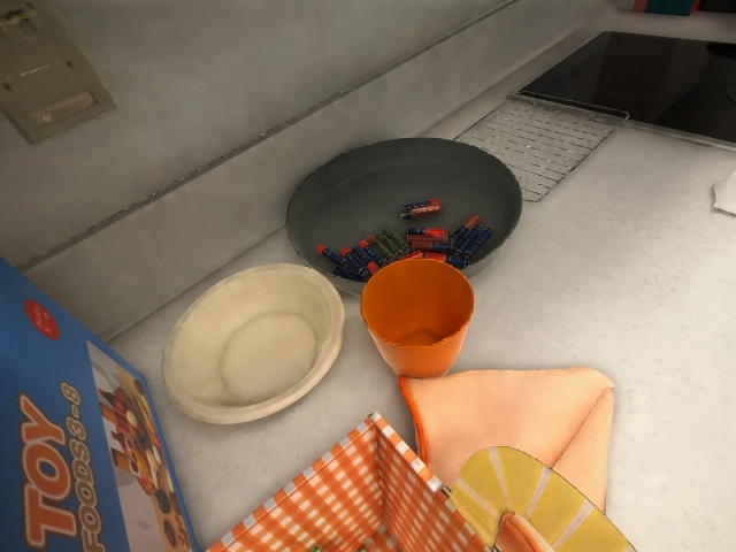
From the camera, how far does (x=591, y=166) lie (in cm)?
46.1

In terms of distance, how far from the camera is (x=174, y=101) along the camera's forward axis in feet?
1.147

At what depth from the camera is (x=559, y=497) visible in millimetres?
142

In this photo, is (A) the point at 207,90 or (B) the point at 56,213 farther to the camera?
(A) the point at 207,90

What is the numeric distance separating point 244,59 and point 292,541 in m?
0.399

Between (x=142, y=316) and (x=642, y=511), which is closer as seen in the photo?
(x=642, y=511)

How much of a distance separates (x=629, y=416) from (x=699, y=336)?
0.320 ft

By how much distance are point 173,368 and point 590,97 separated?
64.0 centimetres

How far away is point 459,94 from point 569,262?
36.8cm

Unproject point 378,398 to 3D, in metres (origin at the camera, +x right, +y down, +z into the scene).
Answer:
(0.009, 0.098, 0.306)

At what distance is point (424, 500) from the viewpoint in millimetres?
178

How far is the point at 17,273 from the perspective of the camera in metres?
0.247

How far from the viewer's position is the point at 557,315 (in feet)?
1.088

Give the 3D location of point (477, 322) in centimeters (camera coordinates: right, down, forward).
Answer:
(9.8, 4.1, 33.9)

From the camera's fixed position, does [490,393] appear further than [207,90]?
No

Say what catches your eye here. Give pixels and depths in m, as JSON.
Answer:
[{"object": "orange cup", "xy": [428, 334], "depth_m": 0.337}, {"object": "cream bowl", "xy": [215, 374], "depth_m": 0.339}]

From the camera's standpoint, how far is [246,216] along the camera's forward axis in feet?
1.459

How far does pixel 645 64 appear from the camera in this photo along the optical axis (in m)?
0.597
